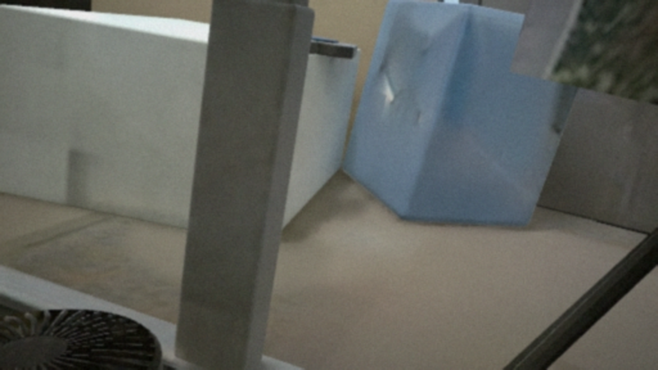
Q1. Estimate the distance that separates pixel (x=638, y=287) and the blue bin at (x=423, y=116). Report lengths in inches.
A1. Approx. 20.4 inches.

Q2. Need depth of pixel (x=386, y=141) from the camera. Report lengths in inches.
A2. Approx. 54.6 inches.

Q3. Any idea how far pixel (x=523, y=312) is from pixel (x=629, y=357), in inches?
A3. Approx. 6.1 inches.

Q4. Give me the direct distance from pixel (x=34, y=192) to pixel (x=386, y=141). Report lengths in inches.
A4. Approx. 28.5 inches.

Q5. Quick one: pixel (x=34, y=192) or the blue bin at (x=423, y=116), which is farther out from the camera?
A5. The blue bin at (x=423, y=116).

